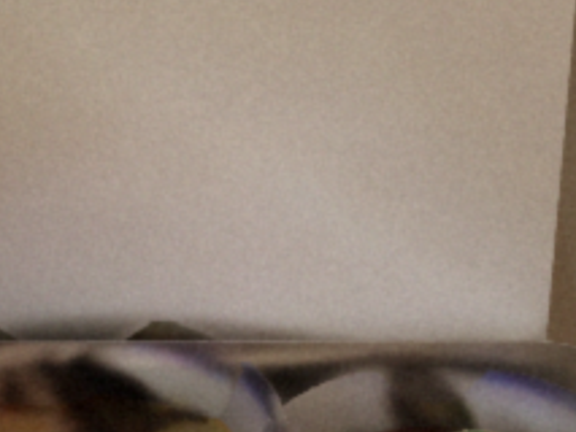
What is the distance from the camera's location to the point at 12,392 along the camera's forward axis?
1.135m

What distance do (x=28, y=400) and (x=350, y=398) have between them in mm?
100

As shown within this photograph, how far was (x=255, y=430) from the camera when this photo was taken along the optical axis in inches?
44.36

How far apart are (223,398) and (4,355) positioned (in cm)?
6.9

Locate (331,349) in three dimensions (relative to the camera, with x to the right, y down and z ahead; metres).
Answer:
(0.013, 0.042, 1.144)

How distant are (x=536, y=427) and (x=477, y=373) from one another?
0.082ft

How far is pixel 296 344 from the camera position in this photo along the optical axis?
45.12 inches

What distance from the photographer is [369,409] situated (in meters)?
1.141

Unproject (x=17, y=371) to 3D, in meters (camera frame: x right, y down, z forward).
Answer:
(-0.083, 0.048, 1.133)

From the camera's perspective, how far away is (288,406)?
112.4cm

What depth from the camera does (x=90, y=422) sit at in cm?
112.9

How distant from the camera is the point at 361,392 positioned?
3.737 feet

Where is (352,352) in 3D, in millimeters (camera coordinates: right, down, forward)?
(20, 43, 1143)

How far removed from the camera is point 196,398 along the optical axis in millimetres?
1140

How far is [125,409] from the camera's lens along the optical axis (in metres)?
1.133
